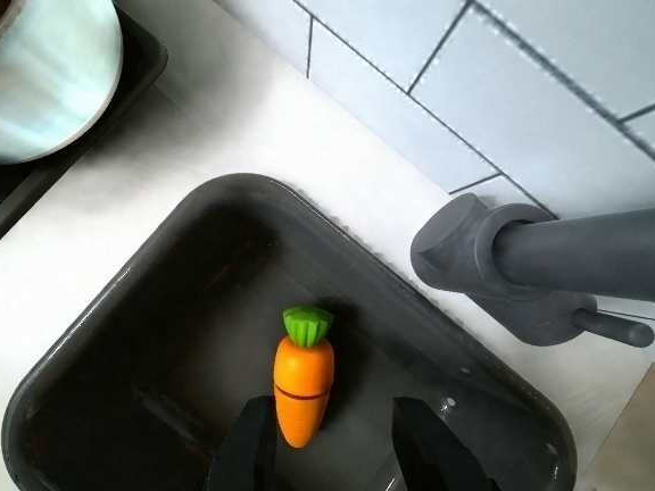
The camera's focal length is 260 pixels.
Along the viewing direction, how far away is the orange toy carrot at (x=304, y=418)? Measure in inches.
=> The orange toy carrot at (x=304, y=418) sits about 5.9 in away.
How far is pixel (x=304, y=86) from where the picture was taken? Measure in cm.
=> 13.7 cm, roughly.
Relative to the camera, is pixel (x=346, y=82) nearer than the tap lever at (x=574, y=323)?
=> No.
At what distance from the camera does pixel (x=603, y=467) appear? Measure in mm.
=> The camera is 139 mm from pixel (x=603, y=467).
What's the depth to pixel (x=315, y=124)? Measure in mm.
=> It's roughly 137 mm from the lens.
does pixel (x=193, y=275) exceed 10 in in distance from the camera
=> No.
